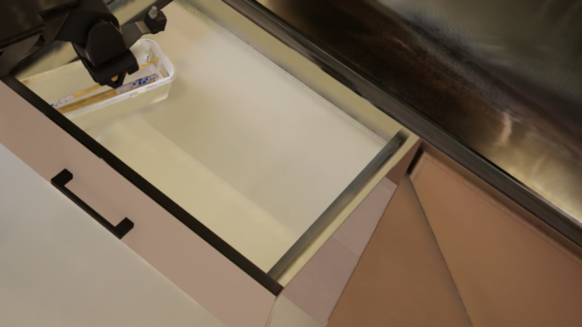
Which is nearer to us in this shot, pixel (x=248, y=158) or pixel (x=126, y=192)? Answer: pixel (x=126, y=192)
Need depth of the chopstick near (x=96, y=85) from the camera. Answer: roughly 1.30 meters
Tell me the distance from the camera to pixel (x=145, y=231). Answer: roughly 1.15 meters
Quick one: depth of pixel (x=134, y=150)? Answer: roughly 1.30 meters
Work out how far pixel (x=94, y=208) is from the camera's viewpoint. Answer: roughly 1.21 meters
